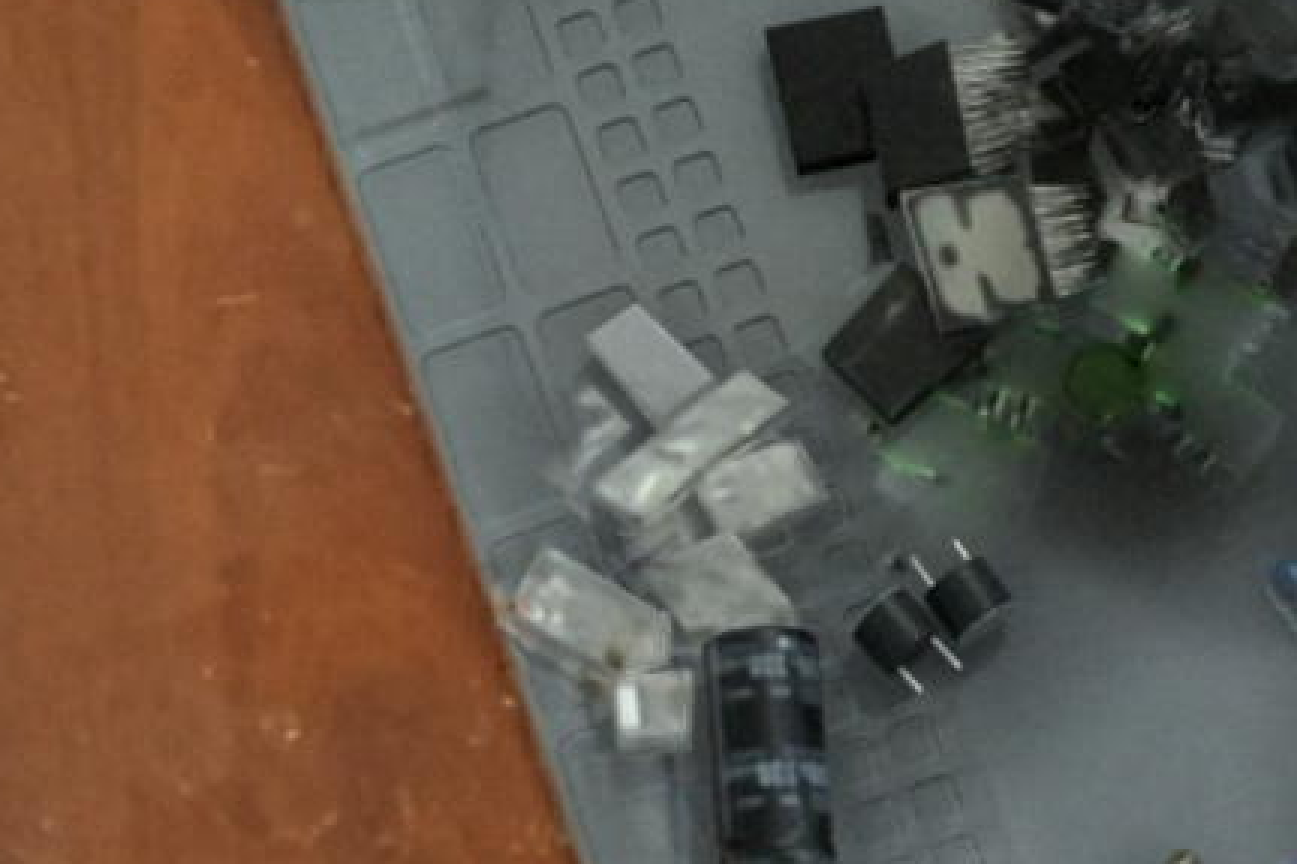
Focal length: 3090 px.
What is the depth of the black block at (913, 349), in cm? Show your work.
Actual size: about 1.9 cm
Endpoints: (864, 303), (948, 382)
Apparent size = sqrt((948 - 864)^2 + (382 - 303)^2) = 115 px
Depth = focal length * actual size / apparent size = 3090 * 1.9 / 115 = 51.1 cm
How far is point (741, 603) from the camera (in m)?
0.49
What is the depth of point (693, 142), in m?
0.52
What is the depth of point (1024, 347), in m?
0.51
